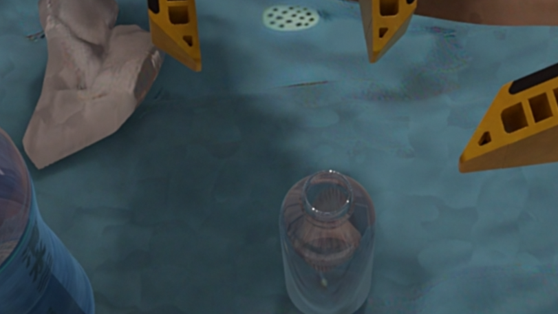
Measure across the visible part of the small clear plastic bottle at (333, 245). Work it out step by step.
Real size ≈ 4.9 cm
Edges: (281, 245), (374, 245)
Size in pixels = 374 - 281 = 93 px
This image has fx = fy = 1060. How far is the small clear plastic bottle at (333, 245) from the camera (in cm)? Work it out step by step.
Distance = focal length × real size / size in pixels = 1060 × 4.9 / 93 = 55.8 cm
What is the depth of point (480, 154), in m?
0.44
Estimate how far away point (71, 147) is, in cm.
68.1
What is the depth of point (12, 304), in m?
0.51
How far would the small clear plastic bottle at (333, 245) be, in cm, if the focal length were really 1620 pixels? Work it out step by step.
Distance = focal length × real size / size in pixels = 1620 × 4.9 / 93 = 85.4 cm
